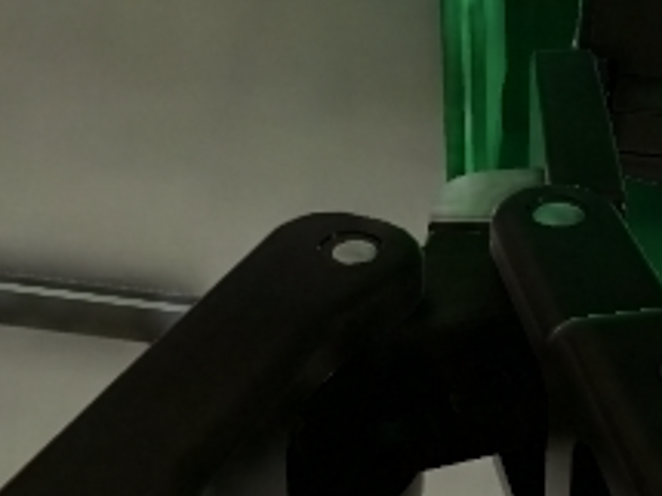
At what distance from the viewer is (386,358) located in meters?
0.119

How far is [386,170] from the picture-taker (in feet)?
0.820

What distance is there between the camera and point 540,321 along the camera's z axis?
11.0 centimetres

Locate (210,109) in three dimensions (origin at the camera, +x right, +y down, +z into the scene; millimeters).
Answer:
(-21, -25, 251)

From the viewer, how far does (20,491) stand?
95 millimetres

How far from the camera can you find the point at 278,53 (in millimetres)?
243

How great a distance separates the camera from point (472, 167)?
18.9cm

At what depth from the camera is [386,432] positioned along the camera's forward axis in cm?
12.6

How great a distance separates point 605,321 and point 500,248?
0.021 m

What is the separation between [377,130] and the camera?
0.808ft

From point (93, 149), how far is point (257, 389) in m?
0.164

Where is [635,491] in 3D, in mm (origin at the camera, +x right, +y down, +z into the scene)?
(19, 15, 88)
